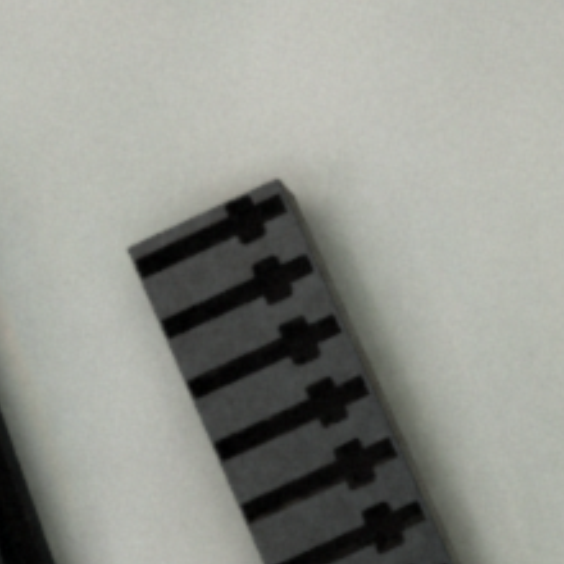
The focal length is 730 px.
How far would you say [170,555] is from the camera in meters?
0.181

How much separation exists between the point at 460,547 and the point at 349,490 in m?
0.034

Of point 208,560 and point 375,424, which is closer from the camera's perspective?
point 375,424

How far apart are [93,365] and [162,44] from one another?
0.269 feet

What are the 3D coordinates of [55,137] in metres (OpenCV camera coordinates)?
(-0.055, -0.036, 0.200)

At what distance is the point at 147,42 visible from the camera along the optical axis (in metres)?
0.198

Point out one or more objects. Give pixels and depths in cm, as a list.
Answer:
- black holder [296,439]: 16.0 cm

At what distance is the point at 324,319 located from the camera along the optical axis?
0.164 meters

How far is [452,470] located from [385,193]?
69mm

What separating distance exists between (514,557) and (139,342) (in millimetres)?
105

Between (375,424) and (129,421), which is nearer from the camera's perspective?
(375,424)

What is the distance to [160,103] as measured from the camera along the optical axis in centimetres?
19.5

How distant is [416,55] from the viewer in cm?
18.1

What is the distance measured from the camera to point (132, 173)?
0.638ft

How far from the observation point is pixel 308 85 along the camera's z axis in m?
0.187

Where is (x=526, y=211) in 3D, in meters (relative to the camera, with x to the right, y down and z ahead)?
(0.060, -0.017, 0.171)

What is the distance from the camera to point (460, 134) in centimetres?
17.7
